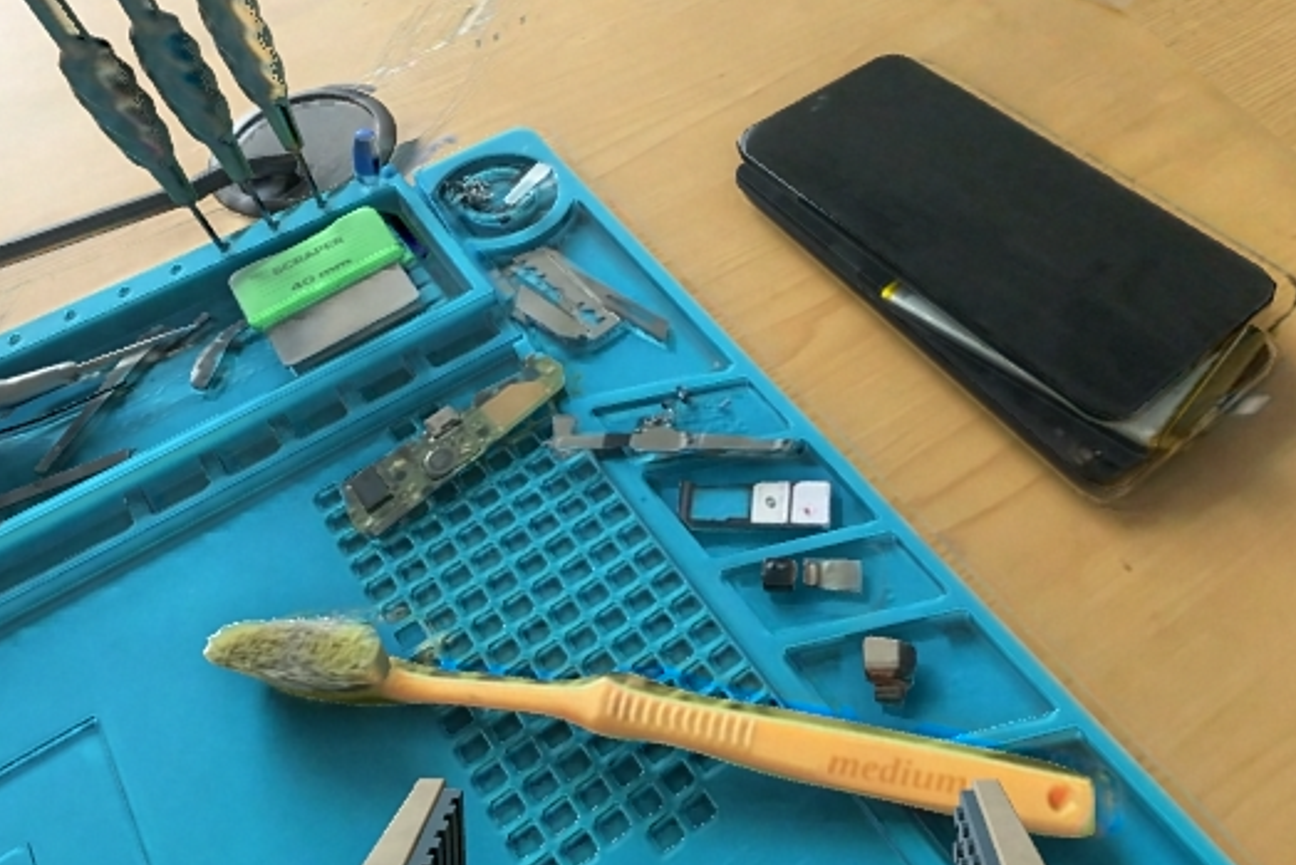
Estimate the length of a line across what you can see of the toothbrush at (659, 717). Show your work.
Actual span: about 19.1 cm
Edges: (211, 634), (1095, 799)
Span in pixels = sqrt((1095 - 211)^2 + (799 - 634)^2) = 899 px
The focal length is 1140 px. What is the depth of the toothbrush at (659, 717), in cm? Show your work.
Distance = focal length * actual span / span in pixels = 1140 * 19.1 / 899 = 24.2 cm
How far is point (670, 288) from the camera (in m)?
0.33
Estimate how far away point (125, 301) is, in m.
0.33
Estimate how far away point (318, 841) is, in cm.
23.8
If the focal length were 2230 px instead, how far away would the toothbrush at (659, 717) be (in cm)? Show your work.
Distance = focal length * actual span / span in pixels = 2230 * 19.1 / 899 = 47.4 cm
